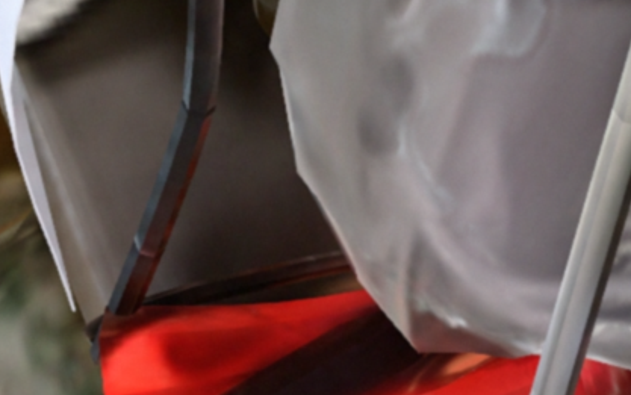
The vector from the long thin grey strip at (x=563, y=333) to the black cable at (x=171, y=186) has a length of 4.3 in.
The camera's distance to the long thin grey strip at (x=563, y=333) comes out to 13.5 in.
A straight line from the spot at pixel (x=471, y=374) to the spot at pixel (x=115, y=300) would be 2.0 in long.
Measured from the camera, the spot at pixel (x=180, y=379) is 18.3 in away.
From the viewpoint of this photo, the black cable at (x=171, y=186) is 17.3 in away.
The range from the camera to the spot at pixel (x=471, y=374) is 18.2 in.
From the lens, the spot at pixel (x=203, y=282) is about 19.1 in away.
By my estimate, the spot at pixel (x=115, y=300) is 18.5 in from the camera.
